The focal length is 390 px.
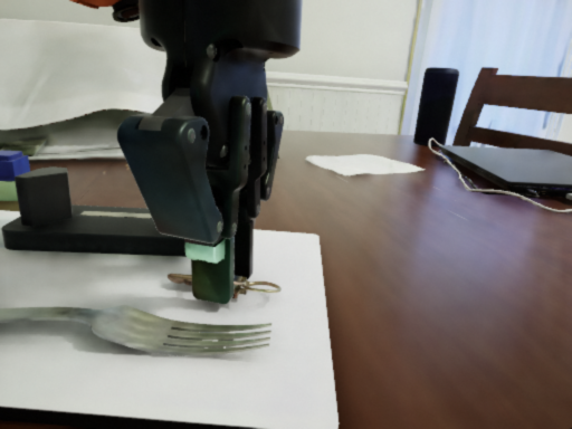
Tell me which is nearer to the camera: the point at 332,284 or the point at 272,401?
the point at 272,401

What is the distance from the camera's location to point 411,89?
1717 mm

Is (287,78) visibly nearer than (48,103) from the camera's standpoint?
No

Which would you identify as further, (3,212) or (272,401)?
(3,212)

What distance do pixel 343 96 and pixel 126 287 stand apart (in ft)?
5.237

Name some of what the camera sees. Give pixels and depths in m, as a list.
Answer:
- dark cylinder speaker (444, 94): 0.915 m
- black laptop (540, 170): 0.606 m
- silver fork (126, 325): 0.185 m
- white napkin (363, 167): 0.656 m

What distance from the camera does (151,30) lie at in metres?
0.165

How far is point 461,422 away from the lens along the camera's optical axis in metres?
0.162

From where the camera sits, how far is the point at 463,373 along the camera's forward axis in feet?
0.624

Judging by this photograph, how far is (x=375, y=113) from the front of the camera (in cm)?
174.5

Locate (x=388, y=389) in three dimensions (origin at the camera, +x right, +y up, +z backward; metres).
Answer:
(0.046, -0.079, -0.177)

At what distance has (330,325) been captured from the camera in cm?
22.1

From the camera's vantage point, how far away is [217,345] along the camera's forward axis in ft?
0.597

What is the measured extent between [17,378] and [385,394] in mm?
154

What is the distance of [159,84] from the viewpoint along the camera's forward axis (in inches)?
23.63

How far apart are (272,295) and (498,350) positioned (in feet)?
0.413

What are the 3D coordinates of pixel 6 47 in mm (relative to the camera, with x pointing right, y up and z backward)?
(-403, 241, -568)

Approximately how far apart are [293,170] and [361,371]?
43.8cm
